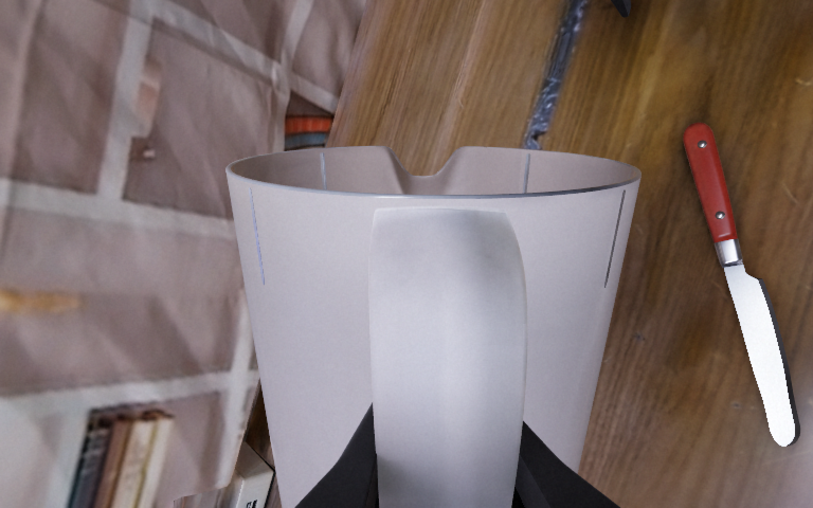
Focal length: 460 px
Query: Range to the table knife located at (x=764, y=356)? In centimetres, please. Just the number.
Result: 28.8
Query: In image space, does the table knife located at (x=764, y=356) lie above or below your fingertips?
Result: above
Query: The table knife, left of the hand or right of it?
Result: right
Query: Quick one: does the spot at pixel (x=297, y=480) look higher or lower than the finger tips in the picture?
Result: lower
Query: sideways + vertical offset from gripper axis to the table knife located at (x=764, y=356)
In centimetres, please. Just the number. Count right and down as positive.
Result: 21.6, 8.9
